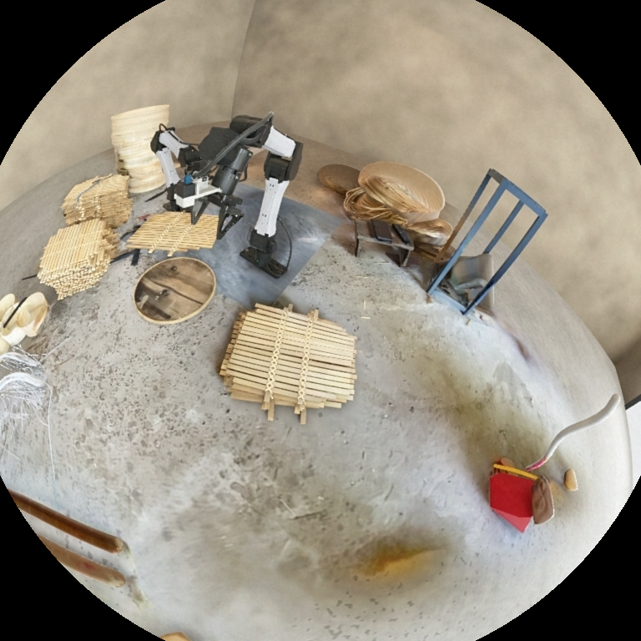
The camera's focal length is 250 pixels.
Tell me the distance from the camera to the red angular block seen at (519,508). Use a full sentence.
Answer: The red angular block seen at (519,508) appears at a camera distance of 424 millimeters.
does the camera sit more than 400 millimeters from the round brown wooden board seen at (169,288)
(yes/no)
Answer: Yes.
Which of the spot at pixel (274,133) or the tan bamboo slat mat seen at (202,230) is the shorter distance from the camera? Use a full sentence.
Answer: In the comparison between the spot at pixel (274,133) and the tan bamboo slat mat seen at (202,230), the closer to the camera is the spot at pixel (274,133).
